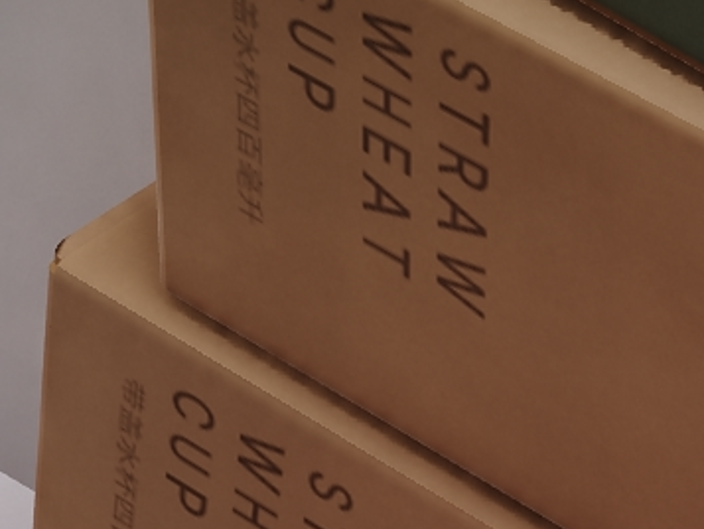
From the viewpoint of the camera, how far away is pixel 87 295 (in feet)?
1.59

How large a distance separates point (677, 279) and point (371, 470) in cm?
5.9

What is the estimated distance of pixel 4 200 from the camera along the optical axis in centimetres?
63.4

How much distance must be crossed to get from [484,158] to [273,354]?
54 mm

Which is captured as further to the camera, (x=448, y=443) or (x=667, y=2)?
(x=448, y=443)

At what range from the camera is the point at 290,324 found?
46.7 cm

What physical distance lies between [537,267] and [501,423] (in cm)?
2.5

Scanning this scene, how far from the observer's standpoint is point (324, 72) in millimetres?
439

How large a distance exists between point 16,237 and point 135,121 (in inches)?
1.43

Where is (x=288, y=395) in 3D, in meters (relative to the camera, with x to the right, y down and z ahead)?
(-0.007, 0.014, 0.471)

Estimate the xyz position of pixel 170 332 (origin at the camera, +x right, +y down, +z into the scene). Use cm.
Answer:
(-2.0, 0.8, 47.9)

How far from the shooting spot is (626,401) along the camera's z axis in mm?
434

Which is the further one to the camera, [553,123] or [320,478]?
[320,478]

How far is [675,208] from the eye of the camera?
413mm

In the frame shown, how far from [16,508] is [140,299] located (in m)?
0.18

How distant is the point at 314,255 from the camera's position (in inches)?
18.01

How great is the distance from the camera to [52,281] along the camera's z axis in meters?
0.49

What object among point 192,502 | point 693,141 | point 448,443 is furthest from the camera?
point 192,502

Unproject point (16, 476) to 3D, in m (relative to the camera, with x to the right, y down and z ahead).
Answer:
(-0.051, 0.032, 0.660)

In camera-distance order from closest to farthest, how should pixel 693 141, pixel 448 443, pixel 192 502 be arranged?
pixel 693 141
pixel 448 443
pixel 192 502

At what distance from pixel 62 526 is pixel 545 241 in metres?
0.10

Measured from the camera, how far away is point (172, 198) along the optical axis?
470 millimetres

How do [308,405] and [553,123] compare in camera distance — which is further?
[308,405]
